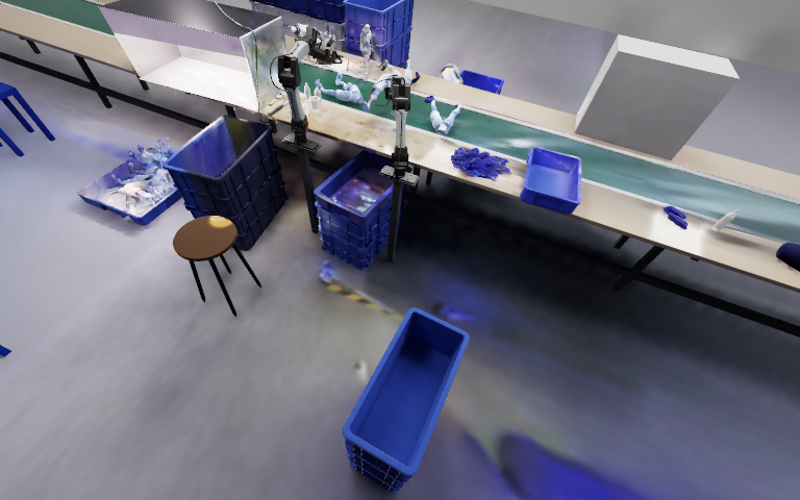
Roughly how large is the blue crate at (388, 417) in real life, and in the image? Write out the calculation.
Physical size ≈ 54.9 cm
Edges: (372, 463), (444, 320)
Size in pixels = sqrt((444 - 372)^2 + (463 - 320)^2) = 160 px
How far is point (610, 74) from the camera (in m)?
2.007
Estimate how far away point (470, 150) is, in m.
2.048
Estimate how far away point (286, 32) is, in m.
3.293
